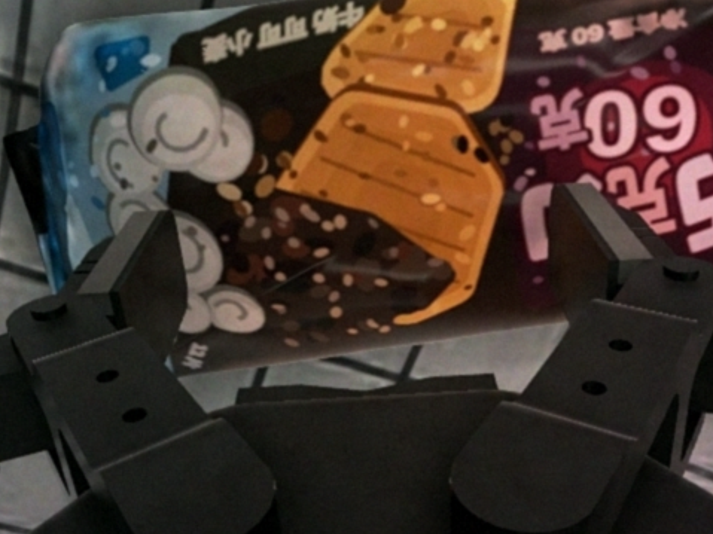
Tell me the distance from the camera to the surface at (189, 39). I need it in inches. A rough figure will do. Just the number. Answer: 6
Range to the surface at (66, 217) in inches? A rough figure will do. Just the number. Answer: 7
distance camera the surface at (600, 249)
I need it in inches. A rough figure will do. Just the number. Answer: 5
